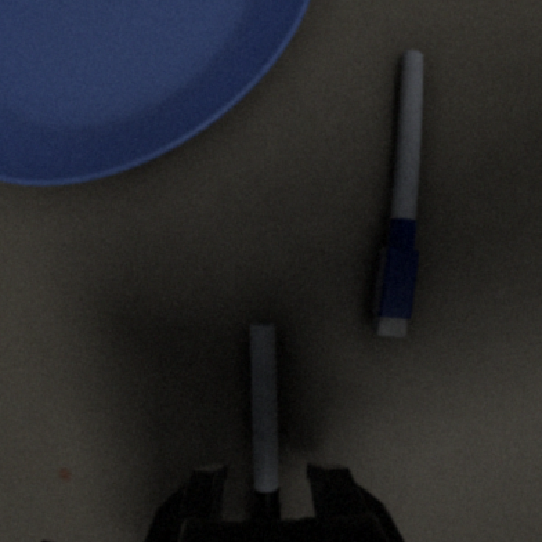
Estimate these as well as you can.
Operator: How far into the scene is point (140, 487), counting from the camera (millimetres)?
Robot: 167 mm
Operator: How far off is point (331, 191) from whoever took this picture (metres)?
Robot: 0.160 m
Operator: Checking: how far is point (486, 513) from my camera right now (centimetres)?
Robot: 16.5 cm
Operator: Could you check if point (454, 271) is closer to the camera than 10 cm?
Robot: no
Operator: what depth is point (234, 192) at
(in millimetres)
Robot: 161 mm
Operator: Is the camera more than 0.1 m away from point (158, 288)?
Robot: yes
